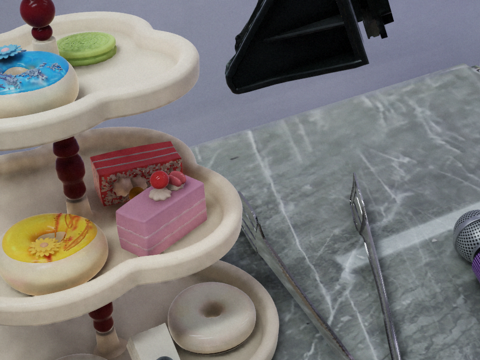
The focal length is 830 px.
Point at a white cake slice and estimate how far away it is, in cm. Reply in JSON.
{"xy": [158, 342], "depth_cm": 62.3}
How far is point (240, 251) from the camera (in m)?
0.798
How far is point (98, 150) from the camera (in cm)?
71.3
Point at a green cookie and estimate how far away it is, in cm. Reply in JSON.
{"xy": [92, 51], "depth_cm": 58.5}
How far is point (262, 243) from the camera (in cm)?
76.4
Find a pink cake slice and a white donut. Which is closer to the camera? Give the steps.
Pink cake slice: pixel (163, 202), depth ~ 58.0 cm
White donut: pixel (225, 324), depth ~ 67.6 cm
Compare the depths: 58.0 < 67.6
Answer: pink cake slice
